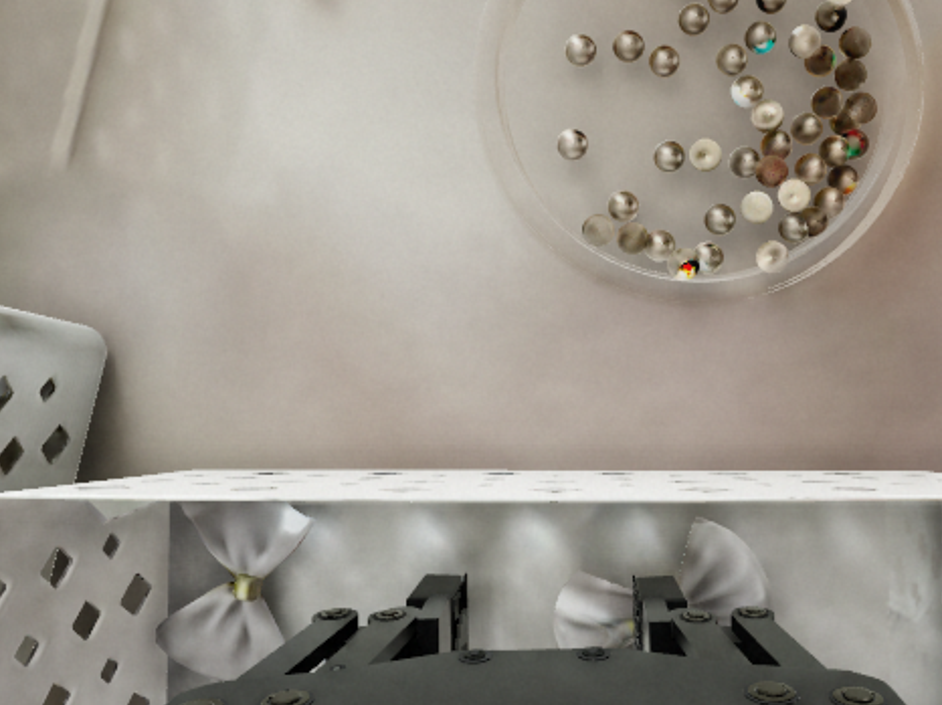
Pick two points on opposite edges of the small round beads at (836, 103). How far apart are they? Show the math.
Real size: about 4.8 cm
Edges: (807, 237), (853, 26)
Apparent size = sqrt((853 - 807)^2 + (237 - 26)^2) = 216 px
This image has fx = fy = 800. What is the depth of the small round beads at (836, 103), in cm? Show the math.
Distance from the camera = focal length * real size / apparent size = 800 * 4.8 / 216 = 17.8 cm
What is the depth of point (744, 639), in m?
0.133
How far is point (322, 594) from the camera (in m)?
0.175
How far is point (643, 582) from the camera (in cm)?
16.0
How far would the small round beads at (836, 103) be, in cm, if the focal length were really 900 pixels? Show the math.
Distance from the camera = focal length * real size / apparent size = 900 * 4.8 / 216 = 20.0 cm
